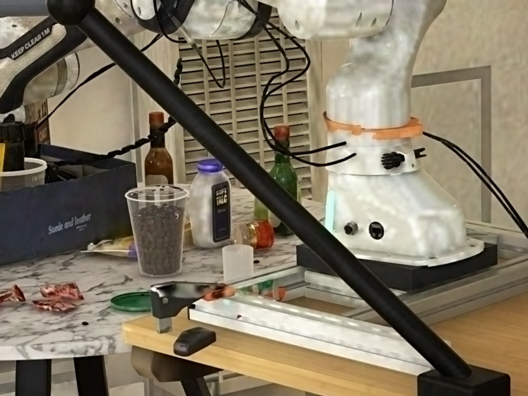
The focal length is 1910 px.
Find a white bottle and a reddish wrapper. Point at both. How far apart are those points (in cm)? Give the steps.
White bottle: at (207, 199), depth ≈ 300.2 cm
Reddish wrapper: at (63, 291), depth ≈ 274.1 cm
Gap across the image ≈ 23.8 cm
Depth gap = 300.2 − 274.1 = 26.1 cm
Total distance = √(gap across the image² + depth gap²) = √(23.8² + 26.1²) = 35.3 cm
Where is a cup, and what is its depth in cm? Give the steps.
Location: (149, 236)
Edges: (156, 184), (156, 276)
Size in pixels = 276 − 184 = 92 px
True size ≈ 14.4 cm
Depth = focal length × true size / size in pixels = 1910 × 14.4 / 92 = 299.0 cm
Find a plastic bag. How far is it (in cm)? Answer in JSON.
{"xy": [123, 247], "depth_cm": 296.4}
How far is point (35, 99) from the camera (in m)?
2.963
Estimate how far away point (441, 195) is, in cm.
247.1
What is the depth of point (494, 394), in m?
2.058
